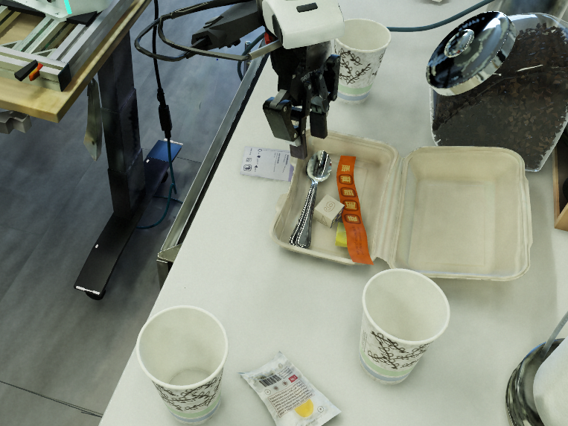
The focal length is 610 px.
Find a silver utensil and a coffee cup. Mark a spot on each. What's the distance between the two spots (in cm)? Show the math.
Silver utensil: pixel (297, 228), depth ≈ 82.1 cm
Coffee cup: pixel (176, 360), depth ≈ 66.5 cm
Offset across the image ≈ 20.3 cm
Depth offset = 82.1 - 66.5 = 15.6 cm
Distance = √(offset across the image² + depth offset²) = √(20.3² + 15.6²) = 25.6 cm
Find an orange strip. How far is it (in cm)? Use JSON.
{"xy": [356, 255], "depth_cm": 76.4}
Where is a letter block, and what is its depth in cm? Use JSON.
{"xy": [324, 210], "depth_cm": 81.6}
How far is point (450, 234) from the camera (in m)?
0.81
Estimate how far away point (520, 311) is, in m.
0.76
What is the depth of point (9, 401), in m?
1.56
